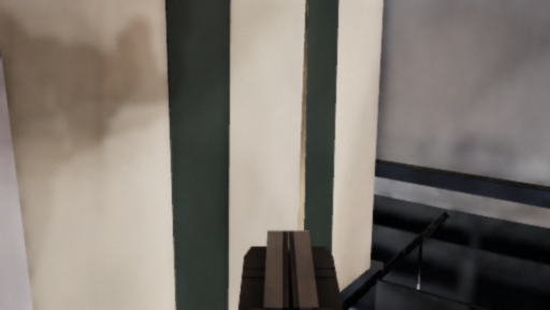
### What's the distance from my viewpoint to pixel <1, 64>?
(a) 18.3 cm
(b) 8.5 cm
a

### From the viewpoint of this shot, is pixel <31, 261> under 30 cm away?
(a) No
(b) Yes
b

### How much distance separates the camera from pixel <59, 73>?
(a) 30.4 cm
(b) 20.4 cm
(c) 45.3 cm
b

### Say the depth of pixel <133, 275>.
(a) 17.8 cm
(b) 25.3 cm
b

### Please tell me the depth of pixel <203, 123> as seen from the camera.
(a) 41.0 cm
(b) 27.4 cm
b

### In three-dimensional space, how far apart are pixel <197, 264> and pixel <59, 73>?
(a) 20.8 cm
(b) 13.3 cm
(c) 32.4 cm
b

